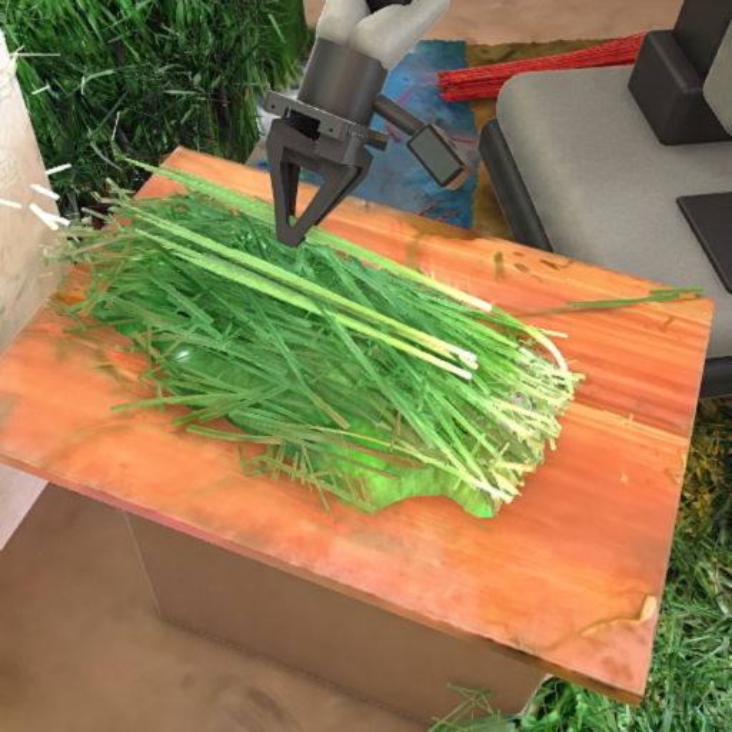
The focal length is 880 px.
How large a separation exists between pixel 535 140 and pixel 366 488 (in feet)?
2.078

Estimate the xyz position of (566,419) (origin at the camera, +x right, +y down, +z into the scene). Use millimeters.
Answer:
(163, 43, 709)

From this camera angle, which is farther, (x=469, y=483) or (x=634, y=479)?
(x=634, y=479)

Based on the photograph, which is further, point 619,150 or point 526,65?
point 526,65

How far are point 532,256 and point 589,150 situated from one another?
320 millimetres

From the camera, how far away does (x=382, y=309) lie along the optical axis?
2.255 ft

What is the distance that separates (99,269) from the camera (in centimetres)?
76.4

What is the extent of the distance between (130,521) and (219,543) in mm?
116

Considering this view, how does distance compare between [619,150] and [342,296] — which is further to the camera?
[619,150]

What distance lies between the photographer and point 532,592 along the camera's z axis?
61.6cm

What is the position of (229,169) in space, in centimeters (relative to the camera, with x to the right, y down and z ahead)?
(-13.9, -20.0, 89.1)

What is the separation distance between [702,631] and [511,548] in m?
0.375

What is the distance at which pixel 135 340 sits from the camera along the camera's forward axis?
74.1cm

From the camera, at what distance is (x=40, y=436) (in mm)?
680

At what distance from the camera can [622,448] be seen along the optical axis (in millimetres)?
694

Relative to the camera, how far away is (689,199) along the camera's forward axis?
102.4cm

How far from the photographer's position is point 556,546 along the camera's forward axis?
0.638 metres
